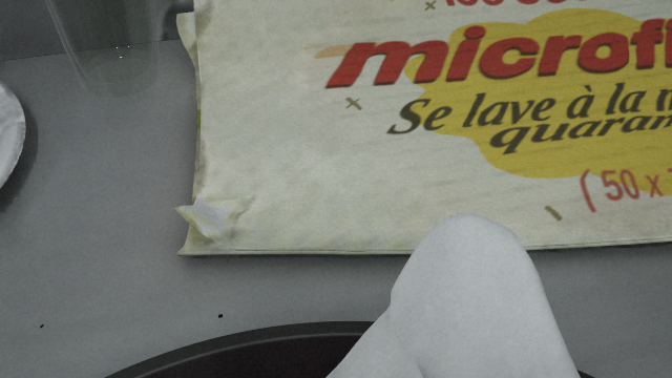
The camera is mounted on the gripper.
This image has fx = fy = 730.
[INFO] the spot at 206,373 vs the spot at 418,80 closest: spot at 206,373
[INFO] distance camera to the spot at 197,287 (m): 0.356
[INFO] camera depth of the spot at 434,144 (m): 0.423
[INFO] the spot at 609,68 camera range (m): 0.484
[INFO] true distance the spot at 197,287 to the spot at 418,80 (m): 0.208
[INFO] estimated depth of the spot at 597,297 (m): 0.347
